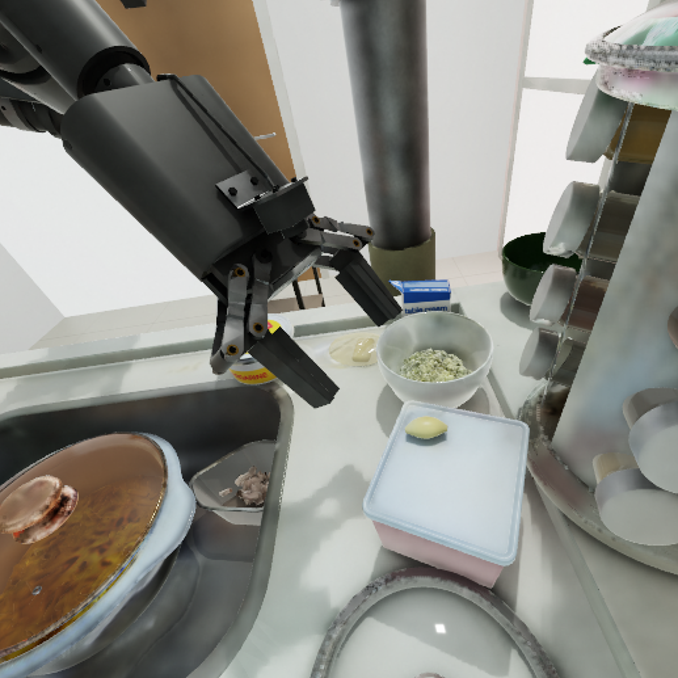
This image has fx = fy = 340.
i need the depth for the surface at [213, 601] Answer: Looking through the camera, the surface at [213, 601] is about 395 millimeters away.
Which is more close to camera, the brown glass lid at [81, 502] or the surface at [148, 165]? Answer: Of the brown glass lid at [81, 502] and the surface at [148, 165], the lower depth value goes to the surface at [148, 165].
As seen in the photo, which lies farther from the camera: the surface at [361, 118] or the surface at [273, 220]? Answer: Of the surface at [361, 118] and the surface at [273, 220], the one sitting further away is the surface at [361, 118].
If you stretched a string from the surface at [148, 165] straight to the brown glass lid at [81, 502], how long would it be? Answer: The Euclidean distance from the surface at [148, 165] to the brown glass lid at [81, 502] measures 405 millimeters.
